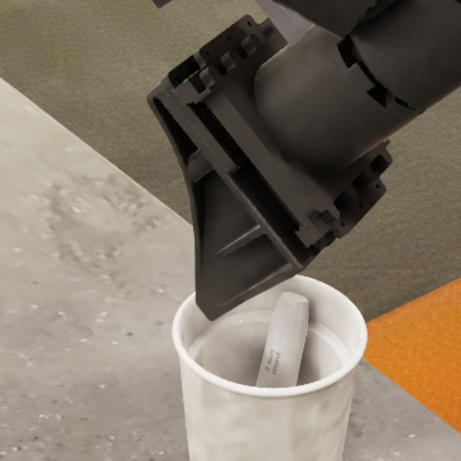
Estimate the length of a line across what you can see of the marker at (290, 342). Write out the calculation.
Physical span ≈ 1.8 cm
Edge pixels: (268, 338), (304, 346)
Span in the image = sqrt((304 - 268)^2 + (346 - 338)^2) = 37 px
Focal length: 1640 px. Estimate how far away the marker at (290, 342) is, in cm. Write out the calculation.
Distance from the camera = focal length * physical span / span in the image = 1640 * 1.8 / 37 = 79.8 cm
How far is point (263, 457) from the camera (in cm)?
76.3
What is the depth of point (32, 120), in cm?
120.5
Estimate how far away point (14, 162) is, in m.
1.159
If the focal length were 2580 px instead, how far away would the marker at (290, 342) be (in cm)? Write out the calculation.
Distance from the camera = focal length * physical span / span in the image = 2580 * 1.8 / 37 = 125.5 cm
